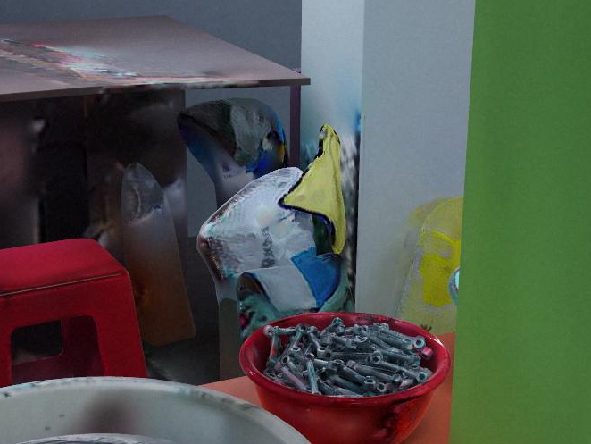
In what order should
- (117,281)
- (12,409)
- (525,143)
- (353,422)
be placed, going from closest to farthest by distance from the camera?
(525,143) < (12,409) < (353,422) < (117,281)

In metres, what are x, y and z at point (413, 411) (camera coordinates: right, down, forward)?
(0.104, 0.167, 0.960)

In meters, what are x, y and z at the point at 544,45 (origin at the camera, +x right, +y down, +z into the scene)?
(0.158, -0.112, 0.689)

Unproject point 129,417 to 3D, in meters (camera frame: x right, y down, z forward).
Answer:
(-0.132, 0.155, 0.860)

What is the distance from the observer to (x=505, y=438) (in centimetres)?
78.6

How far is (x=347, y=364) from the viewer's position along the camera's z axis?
986 mm

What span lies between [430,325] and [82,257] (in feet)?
2.487

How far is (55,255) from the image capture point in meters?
2.045

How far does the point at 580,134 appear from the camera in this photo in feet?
2.143

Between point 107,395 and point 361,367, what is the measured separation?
23.7 centimetres

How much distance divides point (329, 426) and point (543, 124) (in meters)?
0.364

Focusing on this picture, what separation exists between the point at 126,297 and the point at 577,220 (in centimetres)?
139.5

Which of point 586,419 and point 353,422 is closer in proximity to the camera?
point 586,419

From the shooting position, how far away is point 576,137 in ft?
2.160

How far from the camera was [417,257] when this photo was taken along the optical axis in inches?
89.72

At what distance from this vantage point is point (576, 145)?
0.659 m

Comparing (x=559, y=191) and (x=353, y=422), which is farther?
(x=353, y=422)

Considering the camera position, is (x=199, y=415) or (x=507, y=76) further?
(x=199, y=415)

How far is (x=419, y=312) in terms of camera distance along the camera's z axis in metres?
2.307

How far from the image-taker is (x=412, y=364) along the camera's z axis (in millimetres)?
1041

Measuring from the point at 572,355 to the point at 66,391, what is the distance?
0.397 meters

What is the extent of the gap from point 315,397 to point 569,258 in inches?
12.40

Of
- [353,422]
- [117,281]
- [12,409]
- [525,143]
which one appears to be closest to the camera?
[525,143]
